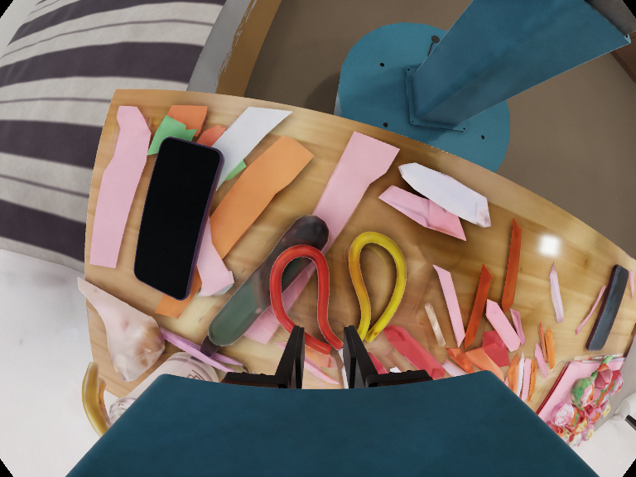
the white strip seen at (x=465, y=205) depth (from camera)	222 mm
shallower of the dark phone seen at (x=180, y=189) and the spot at pixel (x=534, y=415)	the spot at pixel (x=534, y=415)
range the white strip seen at (x=465, y=205) to the dark phone seen at (x=180, y=189)	261 mm
